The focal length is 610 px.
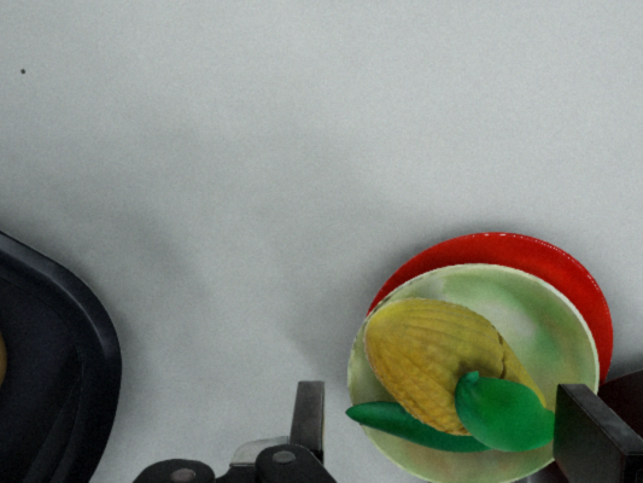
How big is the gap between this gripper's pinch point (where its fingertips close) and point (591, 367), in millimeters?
67

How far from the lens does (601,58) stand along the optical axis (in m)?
0.213

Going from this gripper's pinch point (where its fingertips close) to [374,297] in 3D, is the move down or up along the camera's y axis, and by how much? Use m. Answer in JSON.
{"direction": "up", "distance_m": 0.024}

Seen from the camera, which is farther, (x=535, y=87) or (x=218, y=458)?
(x=218, y=458)

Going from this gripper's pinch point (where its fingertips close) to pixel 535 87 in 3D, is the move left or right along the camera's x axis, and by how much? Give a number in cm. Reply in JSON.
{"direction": "right", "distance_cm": 4.5}

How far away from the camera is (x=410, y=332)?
0.587ft

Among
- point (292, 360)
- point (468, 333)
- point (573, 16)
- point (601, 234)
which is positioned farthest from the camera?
point (292, 360)

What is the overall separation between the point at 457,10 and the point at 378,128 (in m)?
0.048

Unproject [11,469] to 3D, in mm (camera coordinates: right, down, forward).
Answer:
(-137, 101, 270)

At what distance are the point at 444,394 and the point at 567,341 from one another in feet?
0.187

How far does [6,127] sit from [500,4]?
7.23 inches

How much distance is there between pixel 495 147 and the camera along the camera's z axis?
0.223m

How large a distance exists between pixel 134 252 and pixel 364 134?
0.333ft

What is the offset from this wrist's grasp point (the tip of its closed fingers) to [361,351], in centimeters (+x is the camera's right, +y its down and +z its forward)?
(-1.7, -0.7, 4.8)

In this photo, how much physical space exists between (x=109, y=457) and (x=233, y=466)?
0.573 feet

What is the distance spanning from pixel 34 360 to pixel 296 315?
0.111 m

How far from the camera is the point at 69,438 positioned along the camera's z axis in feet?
0.754

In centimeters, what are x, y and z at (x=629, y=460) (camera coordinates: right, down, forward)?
(6.2, 4.4, 12.2)

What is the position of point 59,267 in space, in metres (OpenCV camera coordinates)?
(-0.091, 0.009, 0.213)

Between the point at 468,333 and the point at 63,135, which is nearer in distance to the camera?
the point at 468,333

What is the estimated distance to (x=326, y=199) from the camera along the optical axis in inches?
9.12

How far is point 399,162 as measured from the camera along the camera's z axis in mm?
226

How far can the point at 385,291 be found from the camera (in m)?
0.232

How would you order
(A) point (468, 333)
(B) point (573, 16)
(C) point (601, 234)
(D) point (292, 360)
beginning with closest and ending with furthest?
(A) point (468, 333) < (B) point (573, 16) < (C) point (601, 234) < (D) point (292, 360)

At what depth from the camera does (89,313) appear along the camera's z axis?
0.707ft

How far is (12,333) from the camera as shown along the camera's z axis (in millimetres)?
250

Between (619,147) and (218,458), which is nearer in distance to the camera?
(619,147)
